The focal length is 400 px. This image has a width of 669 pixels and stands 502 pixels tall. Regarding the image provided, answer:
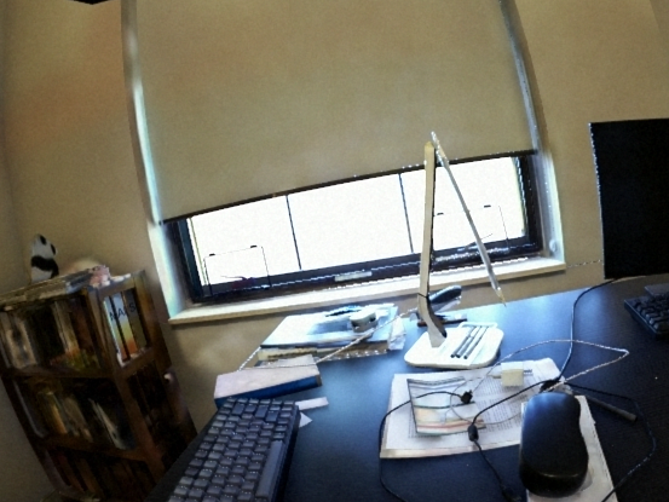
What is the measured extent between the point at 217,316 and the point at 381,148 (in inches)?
28.62

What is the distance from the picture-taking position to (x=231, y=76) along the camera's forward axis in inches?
45.73

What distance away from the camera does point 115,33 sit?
115.4 centimetres

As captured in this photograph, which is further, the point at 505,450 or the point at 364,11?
the point at 364,11

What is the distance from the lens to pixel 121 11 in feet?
3.748

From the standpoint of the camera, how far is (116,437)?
3.658ft

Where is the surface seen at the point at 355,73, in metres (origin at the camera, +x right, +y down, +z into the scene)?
(0.056, -0.523, 1.086)

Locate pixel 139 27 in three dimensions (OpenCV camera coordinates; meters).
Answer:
(-0.733, -0.834, 1.196)

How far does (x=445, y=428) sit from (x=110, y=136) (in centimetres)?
136.5

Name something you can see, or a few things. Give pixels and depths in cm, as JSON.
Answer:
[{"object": "dark pen like stick", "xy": [626, 415], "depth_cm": 38.1}, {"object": "black rounded block", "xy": [551, 438], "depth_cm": 33.3}, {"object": "blue grey keyboard", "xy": [242, 483], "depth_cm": 40.6}, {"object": "desk lamp", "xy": [438, 332], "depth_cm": 73.8}]

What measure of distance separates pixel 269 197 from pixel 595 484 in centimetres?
109.7

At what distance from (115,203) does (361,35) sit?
0.993 metres

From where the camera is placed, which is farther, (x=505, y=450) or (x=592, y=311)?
(x=592, y=311)

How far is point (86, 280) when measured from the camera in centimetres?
102.5

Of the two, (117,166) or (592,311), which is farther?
(117,166)

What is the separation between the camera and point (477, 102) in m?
1.029

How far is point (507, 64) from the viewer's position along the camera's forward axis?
989 mm

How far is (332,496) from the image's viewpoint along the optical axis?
0.406m
